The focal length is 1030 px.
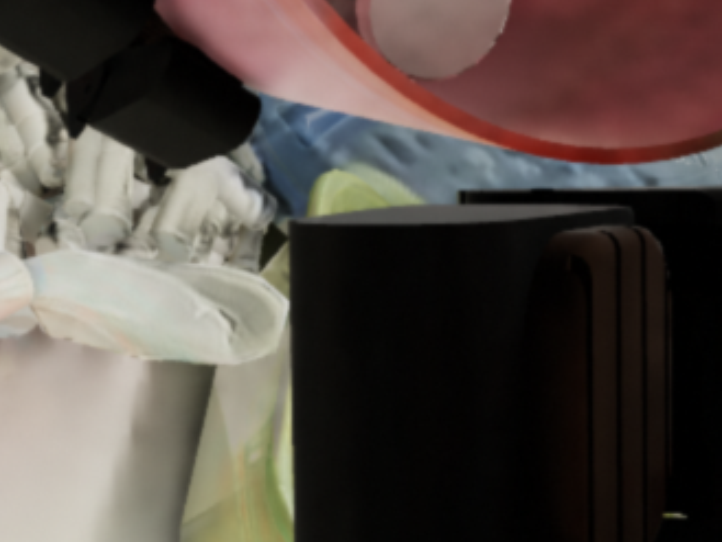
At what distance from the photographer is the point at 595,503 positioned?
5.0 cm

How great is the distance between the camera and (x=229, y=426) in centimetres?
43.8

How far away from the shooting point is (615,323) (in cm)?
5.1

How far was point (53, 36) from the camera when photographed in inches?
6.49

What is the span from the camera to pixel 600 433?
50 mm

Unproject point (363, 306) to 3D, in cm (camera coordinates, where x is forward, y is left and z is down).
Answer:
(4.5, 0.0, 0.1)

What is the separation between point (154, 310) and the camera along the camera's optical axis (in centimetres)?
36.9

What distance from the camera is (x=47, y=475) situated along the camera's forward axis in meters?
0.396

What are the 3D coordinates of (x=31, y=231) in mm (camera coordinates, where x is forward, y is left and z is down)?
(417, 137, -16)

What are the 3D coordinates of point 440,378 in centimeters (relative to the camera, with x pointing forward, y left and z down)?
(4.5, -0.3, 0.5)

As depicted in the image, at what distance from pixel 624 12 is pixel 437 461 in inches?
5.50

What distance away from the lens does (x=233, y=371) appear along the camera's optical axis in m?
0.467

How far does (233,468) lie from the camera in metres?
0.411
